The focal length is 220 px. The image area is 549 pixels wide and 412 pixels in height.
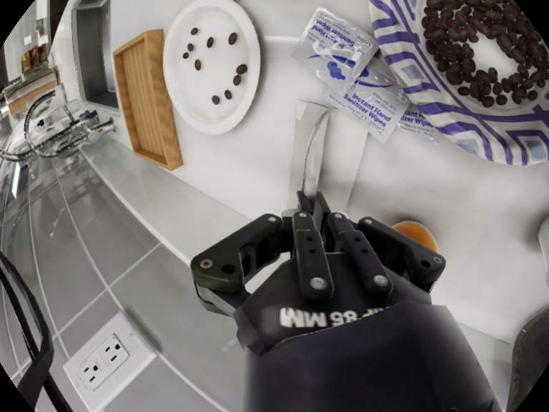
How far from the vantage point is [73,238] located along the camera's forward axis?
248mm

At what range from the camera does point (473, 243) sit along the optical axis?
5.24 inches

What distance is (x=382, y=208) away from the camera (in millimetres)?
175

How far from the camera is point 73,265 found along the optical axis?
0.702ft

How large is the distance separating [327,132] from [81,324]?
13.37 inches

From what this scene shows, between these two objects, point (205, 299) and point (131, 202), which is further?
point (131, 202)

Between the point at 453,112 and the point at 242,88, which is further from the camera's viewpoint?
the point at 242,88

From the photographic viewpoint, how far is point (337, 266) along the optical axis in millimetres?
91

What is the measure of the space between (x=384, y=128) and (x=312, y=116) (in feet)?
0.190

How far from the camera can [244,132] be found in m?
0.218

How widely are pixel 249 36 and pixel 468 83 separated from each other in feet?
0.539

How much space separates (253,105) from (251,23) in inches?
3.15

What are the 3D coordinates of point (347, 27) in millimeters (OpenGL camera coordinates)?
(50, 122, -107)

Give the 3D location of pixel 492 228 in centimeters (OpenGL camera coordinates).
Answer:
(18.2, -1.9, -11.6)

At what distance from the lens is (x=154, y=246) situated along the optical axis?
265mm

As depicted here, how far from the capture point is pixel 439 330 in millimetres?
34
